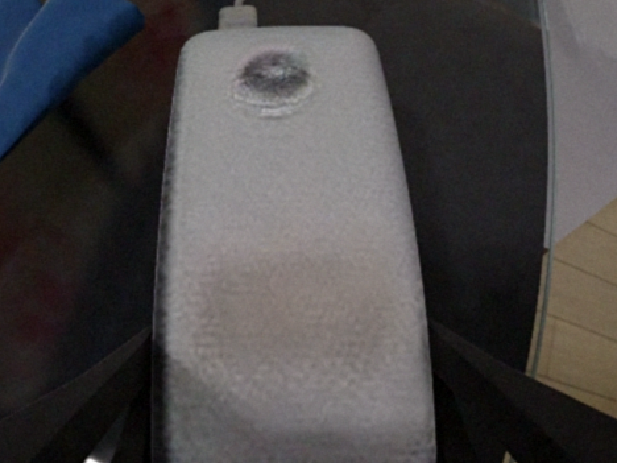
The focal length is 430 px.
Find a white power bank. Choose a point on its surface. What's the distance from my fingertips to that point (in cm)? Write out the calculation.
Where the fingertips would meet: pixel (290, 341), depth ≈ 11.6 cm
White power bank: pixel (306, 392), depth ≈ 9.8 cm
Ahead = object depth − fingertip depth = 9.8 − 11.6 = -1.8 cm
Right of the fingertips ≈ 0.3 cm
Down from the fingertips ≈ 0.9 cm
Total distance = √(ahead² + right² + down²) = √((-1.8)² + 0.3² + 0.9²) = 2.0 cm
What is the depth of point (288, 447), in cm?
9.4
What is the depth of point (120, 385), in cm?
8.5
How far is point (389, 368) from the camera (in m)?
0.099
